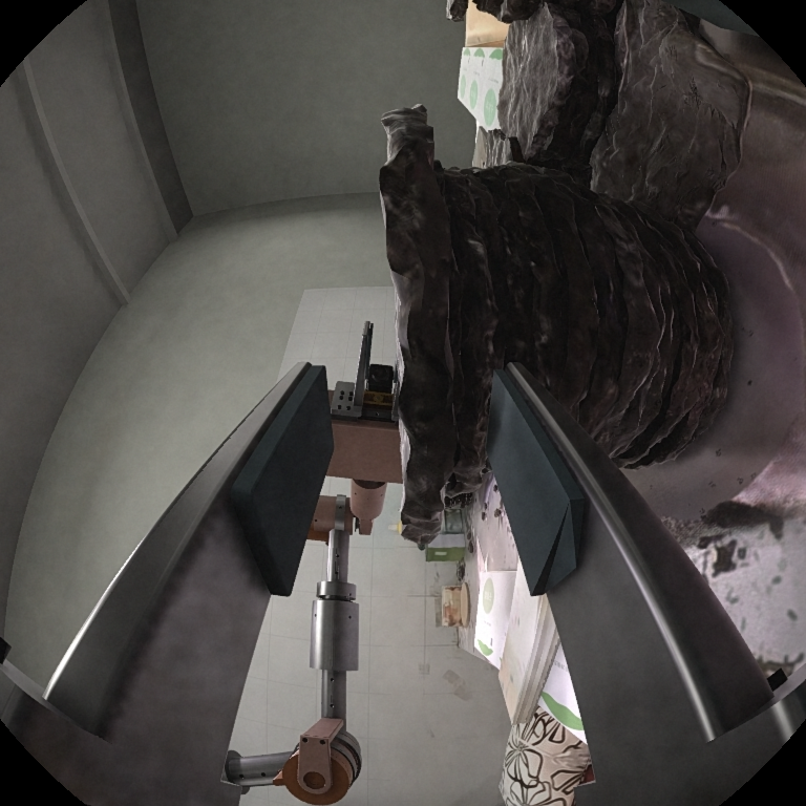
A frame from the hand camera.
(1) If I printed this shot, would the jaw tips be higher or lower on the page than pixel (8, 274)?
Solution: The jaw tips are lower in the shot.
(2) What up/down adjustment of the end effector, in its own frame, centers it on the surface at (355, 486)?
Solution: The TCP, moving up or down in the gripper's own frame to center on the surface at (355, 486), needs to go 22.0 centimeters down.
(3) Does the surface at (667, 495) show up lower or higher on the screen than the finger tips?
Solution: In the photo, the surface at (667, 495) appears lower than the finger tips.
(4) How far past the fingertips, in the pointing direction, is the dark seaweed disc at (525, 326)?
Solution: 6.1 centimeters or so.
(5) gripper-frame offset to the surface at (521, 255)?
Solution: Go 4.5 centimeters right, 3.3 centimeters up and 7.1 centimeters forward.
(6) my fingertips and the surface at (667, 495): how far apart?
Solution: It measures 24.4 centimeters.
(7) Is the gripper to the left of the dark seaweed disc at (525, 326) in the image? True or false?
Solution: true
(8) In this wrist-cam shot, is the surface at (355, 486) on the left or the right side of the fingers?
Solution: That's left.
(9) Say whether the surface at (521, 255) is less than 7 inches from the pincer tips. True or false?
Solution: true
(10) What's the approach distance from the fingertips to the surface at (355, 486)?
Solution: The surface at (355, 486) is 23.8 centimeters ahead.
